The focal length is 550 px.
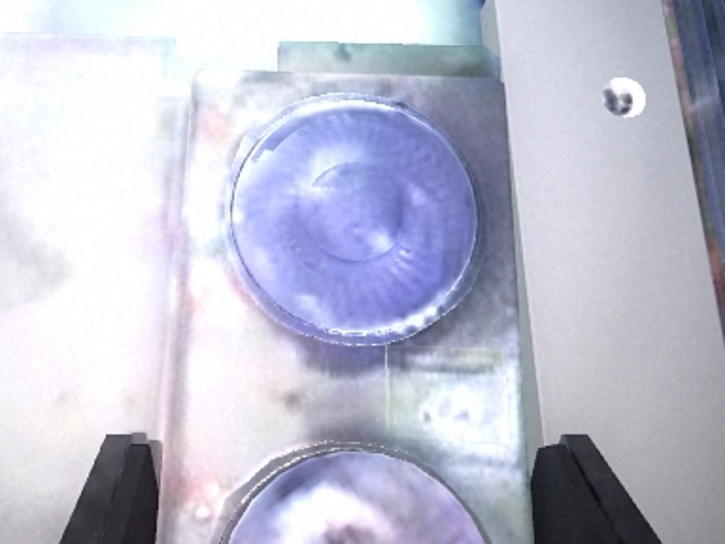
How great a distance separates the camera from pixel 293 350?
9.8 cm

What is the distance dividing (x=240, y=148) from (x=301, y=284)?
2.9 centimetres

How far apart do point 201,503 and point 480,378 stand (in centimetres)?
5.2

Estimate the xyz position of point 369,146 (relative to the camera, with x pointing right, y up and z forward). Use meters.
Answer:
(0.001, 0.024, 0.106)

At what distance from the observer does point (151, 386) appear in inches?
4.01

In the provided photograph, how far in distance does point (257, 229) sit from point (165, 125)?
1.44 inches

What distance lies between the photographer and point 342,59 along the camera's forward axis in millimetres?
123

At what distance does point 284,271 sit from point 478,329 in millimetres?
36

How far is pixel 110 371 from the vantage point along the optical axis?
0.10 m

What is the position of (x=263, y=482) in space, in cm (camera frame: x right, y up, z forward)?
(-1.7, -3.5, 9.2)

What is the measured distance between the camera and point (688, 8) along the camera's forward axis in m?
0.24

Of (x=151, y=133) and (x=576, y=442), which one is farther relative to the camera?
(x=151, y=133)

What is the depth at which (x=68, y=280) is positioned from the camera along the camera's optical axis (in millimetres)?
104

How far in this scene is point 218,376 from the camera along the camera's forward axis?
95mm

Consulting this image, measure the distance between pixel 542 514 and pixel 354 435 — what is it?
0.107ft

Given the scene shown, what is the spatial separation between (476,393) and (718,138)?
182mm

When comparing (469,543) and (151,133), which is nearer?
(469,543)

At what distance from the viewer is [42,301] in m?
0.10

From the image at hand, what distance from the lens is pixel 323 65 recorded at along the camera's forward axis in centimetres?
12.2

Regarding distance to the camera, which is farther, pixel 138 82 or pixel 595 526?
pixel 138 82

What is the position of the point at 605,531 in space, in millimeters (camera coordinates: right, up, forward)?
(32, -35, 80)
